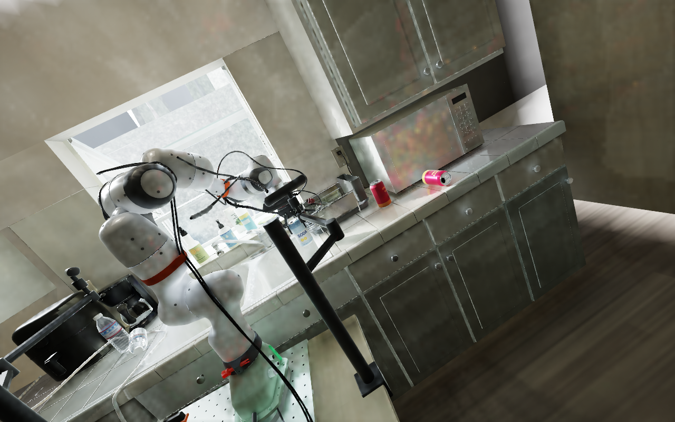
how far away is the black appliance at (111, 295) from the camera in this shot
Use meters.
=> Close to 1.23m.
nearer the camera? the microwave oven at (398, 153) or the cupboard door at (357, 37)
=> I'd say the cupboard door.
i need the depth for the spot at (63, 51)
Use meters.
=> Its depth is about 1.12m.
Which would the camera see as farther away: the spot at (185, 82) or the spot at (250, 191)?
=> Probably the spot at (185, 82).
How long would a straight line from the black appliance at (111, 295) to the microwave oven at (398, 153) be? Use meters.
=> Looks like 1.50m.
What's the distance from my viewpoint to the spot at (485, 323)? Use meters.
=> 1.28m or so.
